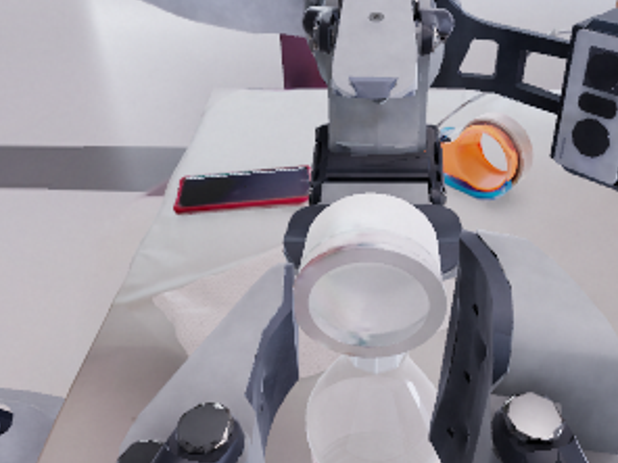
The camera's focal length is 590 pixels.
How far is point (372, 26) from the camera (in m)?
0.156
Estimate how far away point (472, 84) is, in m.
0.293
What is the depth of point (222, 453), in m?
0.079
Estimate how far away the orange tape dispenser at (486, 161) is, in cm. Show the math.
Physical size ≈ 10.5 cm
Edges: (486, 112), (486, 199)
Apparent size = 199 - 112 = 87 px
Distance from the camera = focal length · physical size / apparent size = 590 · 10.5 / 87 = 71.2 cm
